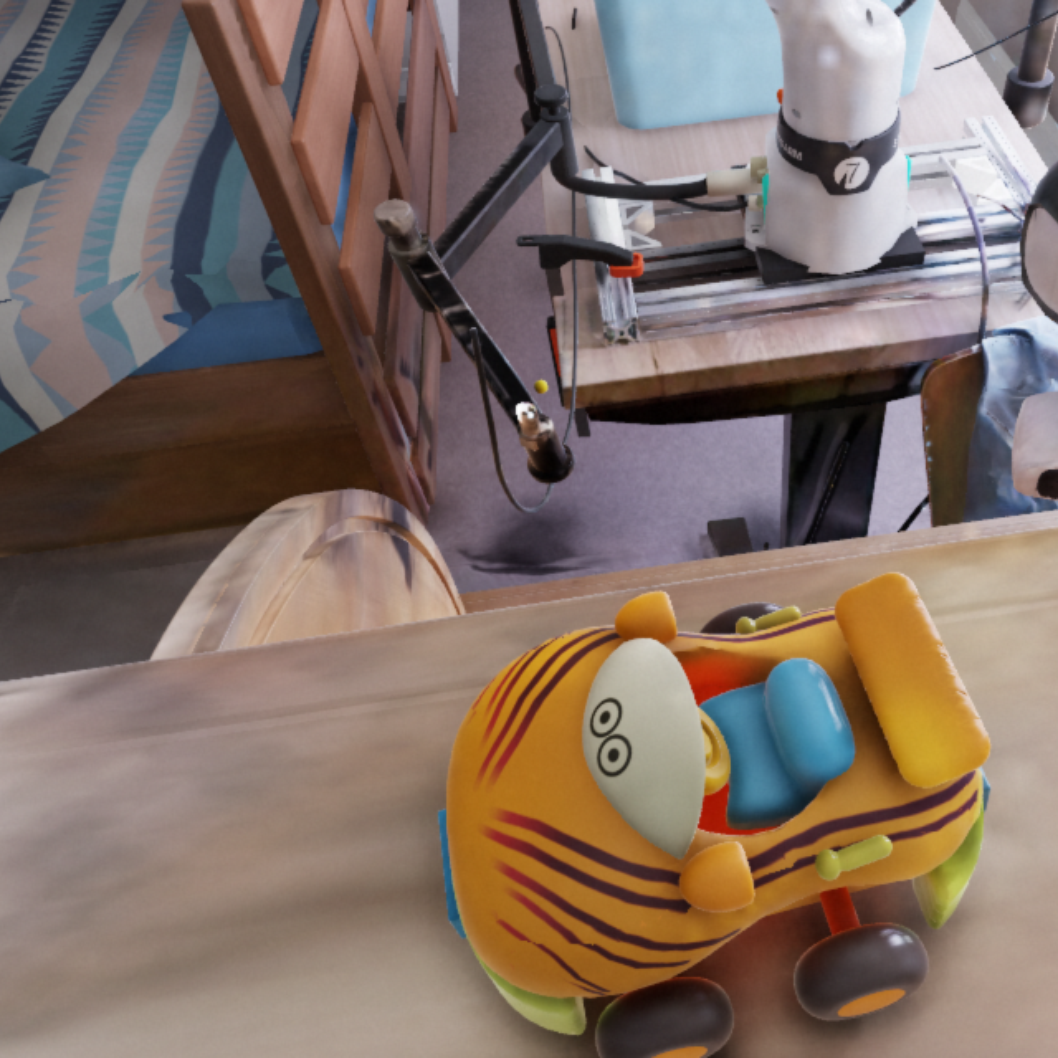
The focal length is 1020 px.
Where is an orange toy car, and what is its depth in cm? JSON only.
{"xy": [786, 795], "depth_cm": 21.3}
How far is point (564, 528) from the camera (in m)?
1.875
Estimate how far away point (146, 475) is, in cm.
172.8
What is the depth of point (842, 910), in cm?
22.3
